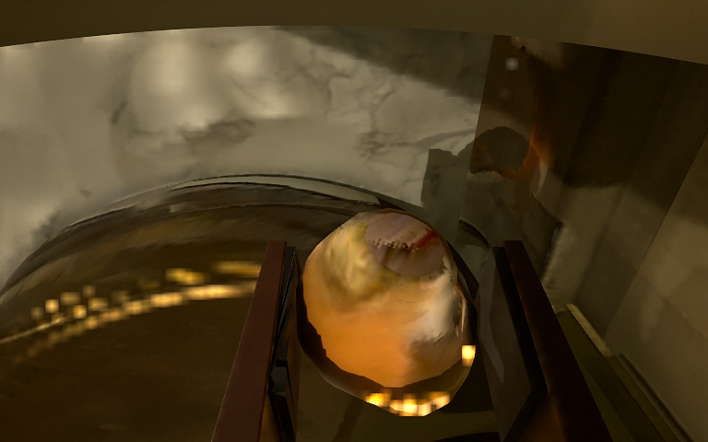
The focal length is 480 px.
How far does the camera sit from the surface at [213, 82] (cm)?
18

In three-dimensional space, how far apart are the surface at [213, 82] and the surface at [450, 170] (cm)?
11

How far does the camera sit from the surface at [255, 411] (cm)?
8

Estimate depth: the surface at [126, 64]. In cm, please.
18

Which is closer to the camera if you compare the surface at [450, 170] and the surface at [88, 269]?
surface at [88, 269]

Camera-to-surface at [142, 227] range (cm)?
18

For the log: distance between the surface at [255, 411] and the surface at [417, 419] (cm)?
18

